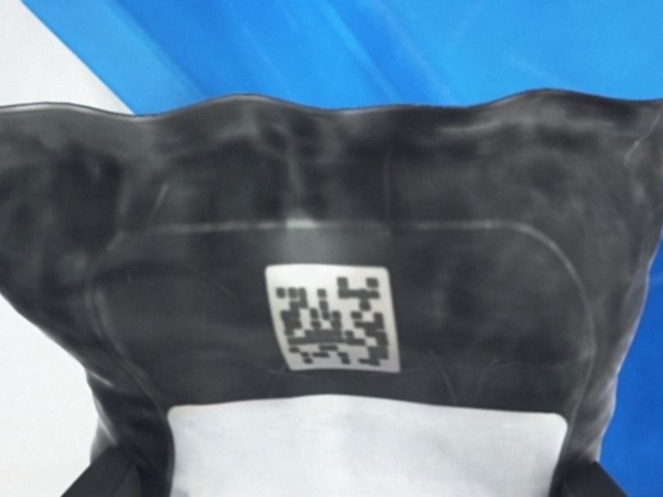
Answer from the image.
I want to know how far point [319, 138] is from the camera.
Close to 9.0 cm.
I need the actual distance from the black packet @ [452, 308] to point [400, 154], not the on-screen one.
Looks like 1.7 cm.
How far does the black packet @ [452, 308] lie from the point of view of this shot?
It's about 9.3 cm away.
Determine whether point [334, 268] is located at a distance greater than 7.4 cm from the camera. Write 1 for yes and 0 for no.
1
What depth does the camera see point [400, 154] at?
Its depth is about 9.3 cm.
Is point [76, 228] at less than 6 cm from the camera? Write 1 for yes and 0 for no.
0
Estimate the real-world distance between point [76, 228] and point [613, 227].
Looks like 5.8 cm.
